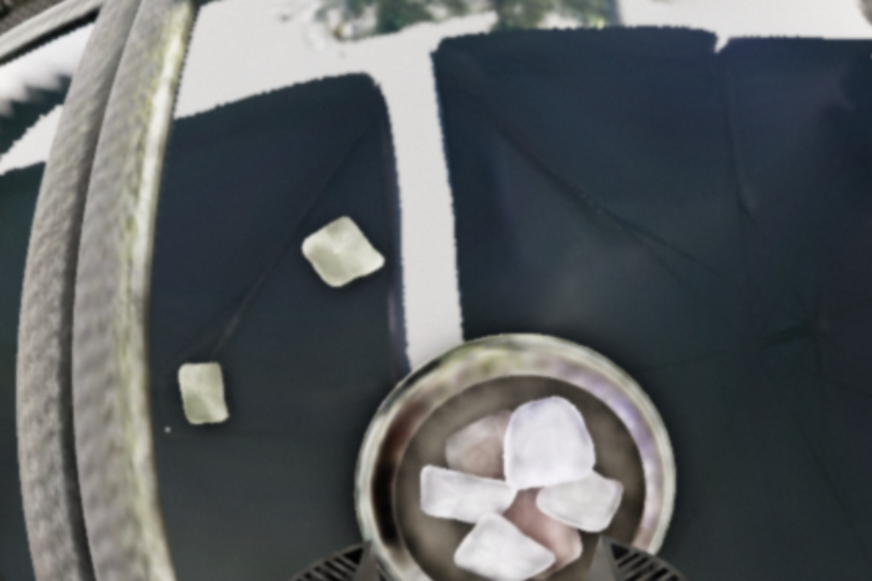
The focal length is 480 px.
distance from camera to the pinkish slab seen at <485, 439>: 163 mm
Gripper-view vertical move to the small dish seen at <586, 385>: up
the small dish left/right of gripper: right
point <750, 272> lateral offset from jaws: 125 mm to the right
